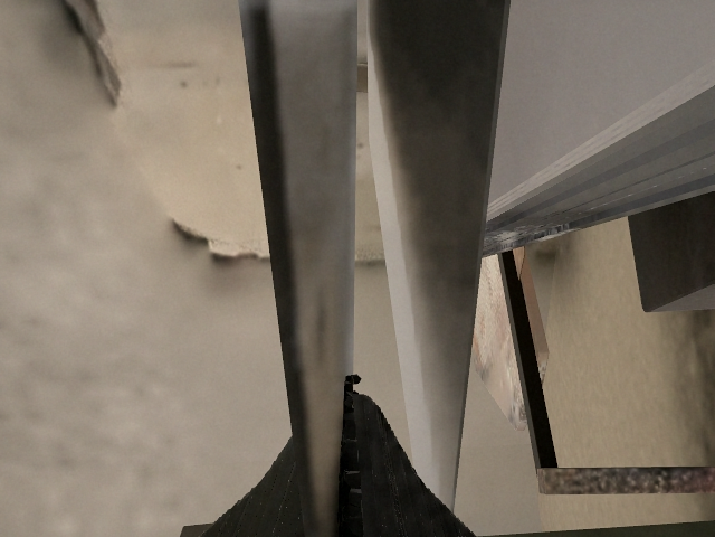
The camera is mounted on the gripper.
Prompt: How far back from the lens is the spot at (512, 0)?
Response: Approx. 9.7 cm

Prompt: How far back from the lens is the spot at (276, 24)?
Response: Approx. 1.9 cm

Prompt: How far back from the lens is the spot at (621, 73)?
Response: Approx. 6.2 cm

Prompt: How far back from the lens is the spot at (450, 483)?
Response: Approx. 17.5 cm

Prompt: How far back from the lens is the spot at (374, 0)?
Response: Approx. 34.5 cm

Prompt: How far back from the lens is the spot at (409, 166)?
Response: Approx. 22.9 cm

